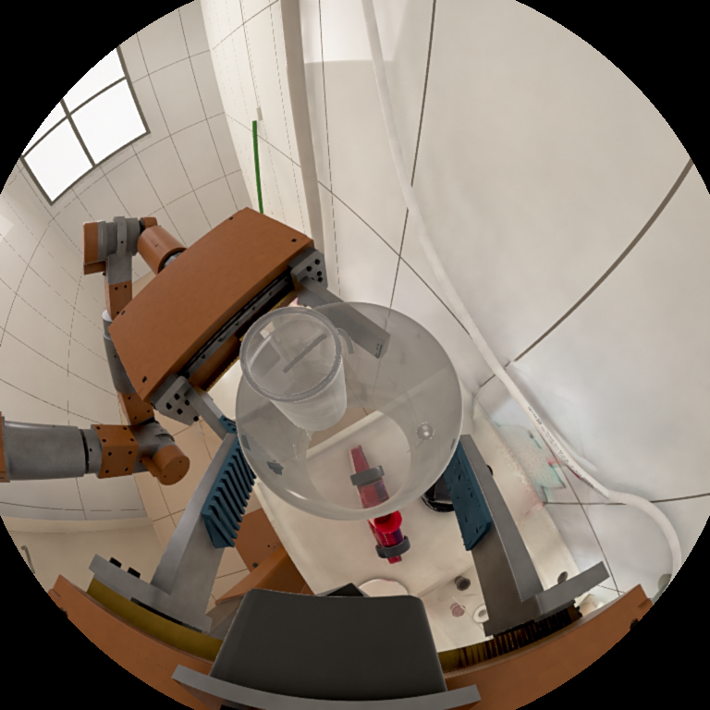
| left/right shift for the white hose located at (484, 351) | 19 cm to the right |
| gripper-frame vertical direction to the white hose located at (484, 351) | down |
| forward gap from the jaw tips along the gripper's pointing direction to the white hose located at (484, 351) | 24 cm |
